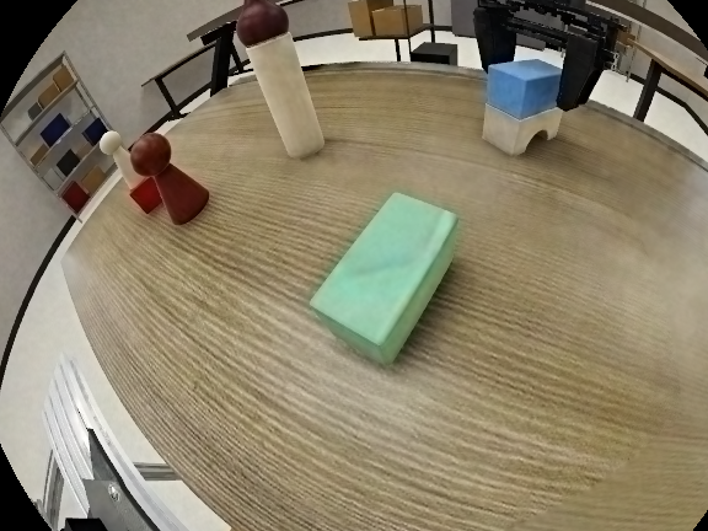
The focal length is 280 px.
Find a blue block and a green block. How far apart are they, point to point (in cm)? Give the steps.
Blue block: at (523, 82), depth: about 11.2 cm
Green block: at (417, 259), depth: about 9.3 cm
Difference in the image plane: about 12.2 cm
Depth difference = 11.2 - 9.3 = 1.9 cm
Distance = sqrt(difference in the image plane^2 + depth difference^2) = sqrt(12.2^2 + 1.9^2) = 12.3 cm
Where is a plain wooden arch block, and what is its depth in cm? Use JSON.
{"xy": [547, 123], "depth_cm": 14.9}
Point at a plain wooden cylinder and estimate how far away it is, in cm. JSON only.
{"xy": [280, 52], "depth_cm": 12.0}
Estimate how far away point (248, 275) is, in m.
0.140
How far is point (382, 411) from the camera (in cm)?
9.8
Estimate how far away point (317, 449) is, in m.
0.093
